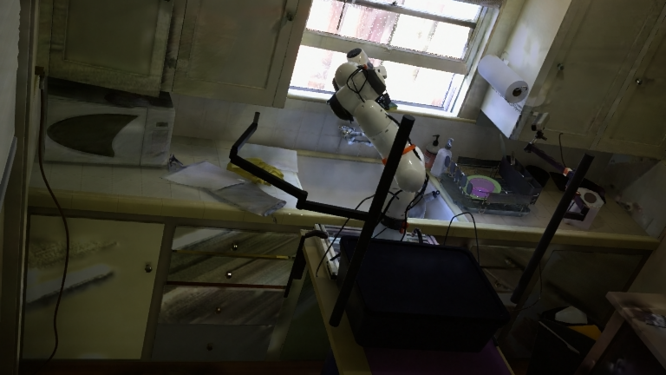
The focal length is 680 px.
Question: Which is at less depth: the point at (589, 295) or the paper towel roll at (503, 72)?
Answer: paper towel roll at (503, 72)

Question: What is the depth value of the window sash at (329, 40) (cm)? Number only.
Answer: 300

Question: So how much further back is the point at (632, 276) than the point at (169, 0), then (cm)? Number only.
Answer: 123

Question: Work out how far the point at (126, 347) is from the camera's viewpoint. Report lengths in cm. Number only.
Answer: 287

